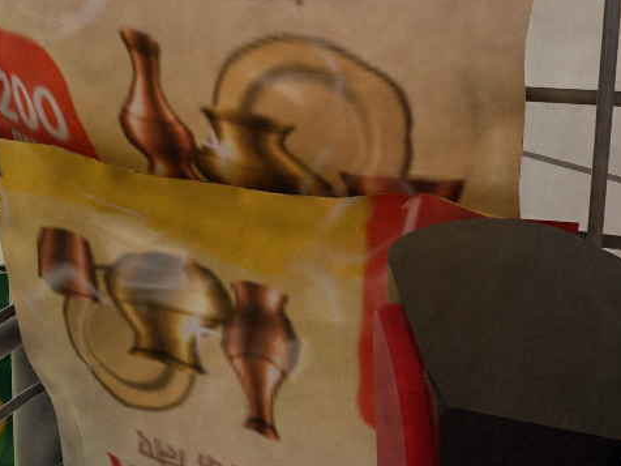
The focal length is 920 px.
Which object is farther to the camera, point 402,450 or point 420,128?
point 420,128

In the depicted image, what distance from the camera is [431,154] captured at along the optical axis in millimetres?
155

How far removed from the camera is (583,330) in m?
0.091

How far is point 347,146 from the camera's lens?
15.5cm

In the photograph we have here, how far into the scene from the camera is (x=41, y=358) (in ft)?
0.707

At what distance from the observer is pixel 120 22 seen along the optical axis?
0.162 meters

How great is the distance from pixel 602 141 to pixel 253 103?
0.059 meters

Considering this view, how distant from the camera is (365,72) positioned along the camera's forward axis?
148mm

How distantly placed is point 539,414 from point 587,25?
56.6 centimetres

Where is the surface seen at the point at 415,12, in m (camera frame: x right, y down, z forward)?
(0.016, -0.034, 0.140)

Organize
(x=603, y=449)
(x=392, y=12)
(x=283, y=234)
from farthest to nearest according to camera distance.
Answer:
1. (x=283, y=234)
2. (x=392, y=12)
3. (x=603, y=449)

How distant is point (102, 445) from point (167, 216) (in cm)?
6.6

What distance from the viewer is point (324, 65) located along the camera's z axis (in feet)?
0.490

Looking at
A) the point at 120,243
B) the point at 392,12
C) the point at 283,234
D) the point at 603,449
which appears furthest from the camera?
the point at 120,243

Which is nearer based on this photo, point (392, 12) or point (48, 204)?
point (392, 12)

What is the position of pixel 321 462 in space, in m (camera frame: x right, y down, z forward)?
(0.002, 0.045, 0.179)

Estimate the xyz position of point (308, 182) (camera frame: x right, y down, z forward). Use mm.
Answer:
(0, -9, 165)

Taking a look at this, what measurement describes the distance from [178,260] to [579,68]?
0.486 meters

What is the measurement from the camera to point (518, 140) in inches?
5.89

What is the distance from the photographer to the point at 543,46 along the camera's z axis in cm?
61.5

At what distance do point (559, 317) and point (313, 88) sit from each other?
71 mm

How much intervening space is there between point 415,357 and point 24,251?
5.36 inches

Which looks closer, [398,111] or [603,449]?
[603,449]
